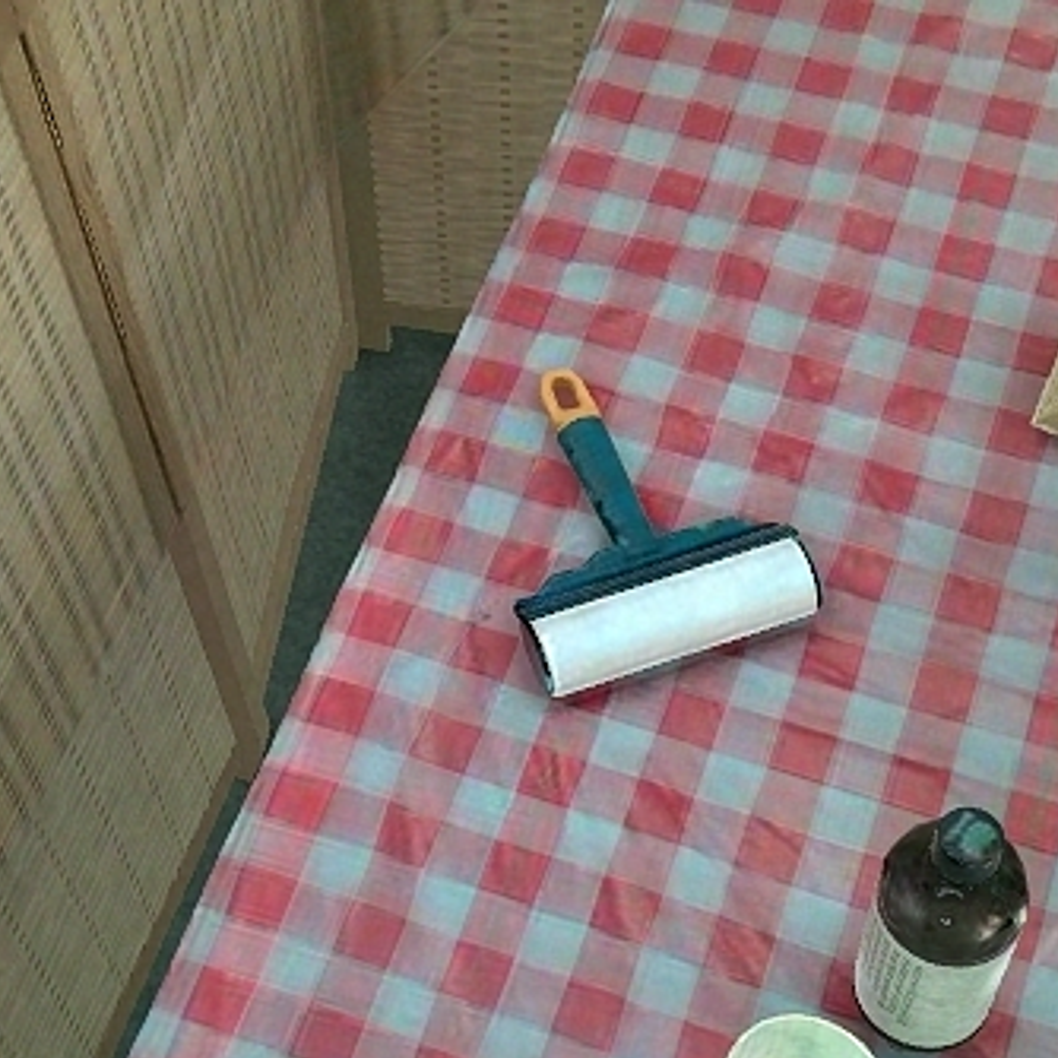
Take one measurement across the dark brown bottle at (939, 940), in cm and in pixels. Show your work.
True size ≈ 6.2 cm
Edge pixels: (868, 920), (1006, 960)
Size in pixels = √((1006 - 868)² + (960 - 920)²) = 144 px
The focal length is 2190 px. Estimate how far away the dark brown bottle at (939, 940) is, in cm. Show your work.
Depth = focal length · true size / size in pixels = 2190 · 6.2 / 144 = 94.3 cm
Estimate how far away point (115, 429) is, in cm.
156.1
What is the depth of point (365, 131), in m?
2.018
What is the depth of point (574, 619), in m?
1.196
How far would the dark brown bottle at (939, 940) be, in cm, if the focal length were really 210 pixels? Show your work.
Depth = focal length · true size / size in pixels = 210 · 6.2 / 144 = 9.0 cm
